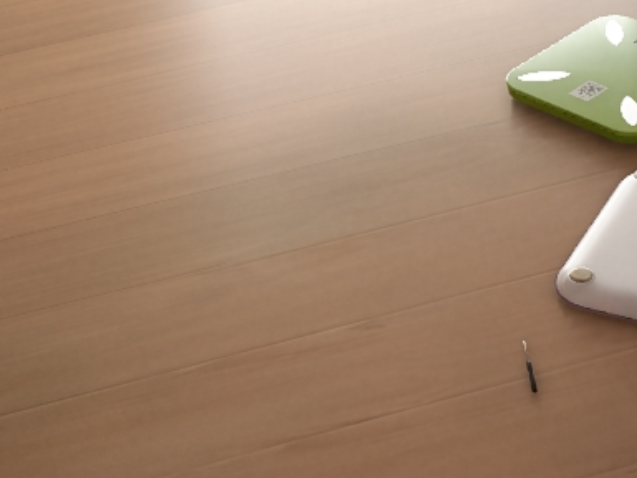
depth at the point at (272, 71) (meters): 2.44
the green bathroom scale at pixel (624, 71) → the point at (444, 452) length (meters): 0.76
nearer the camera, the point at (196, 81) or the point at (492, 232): point at (492, 232)
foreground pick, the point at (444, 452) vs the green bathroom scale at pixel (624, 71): point at (444, 452)
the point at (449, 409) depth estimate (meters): 1.79
